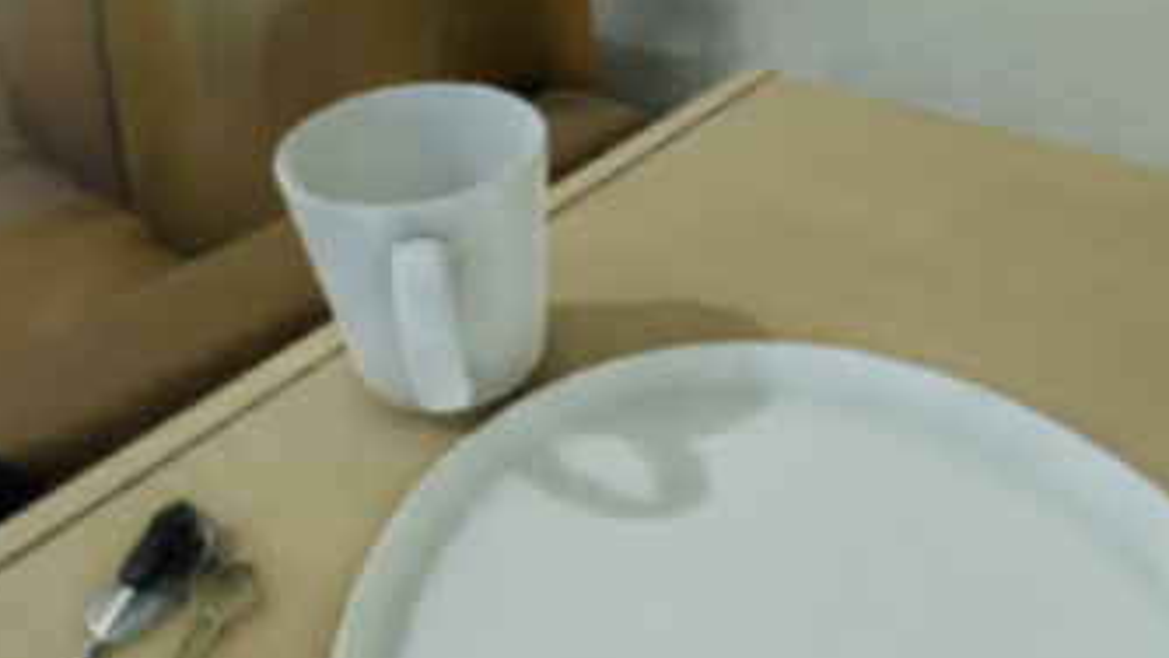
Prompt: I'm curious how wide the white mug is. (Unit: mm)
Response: approximately 82mm

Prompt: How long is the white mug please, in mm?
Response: approximately 124mm

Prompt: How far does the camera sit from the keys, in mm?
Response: approximately 254mm

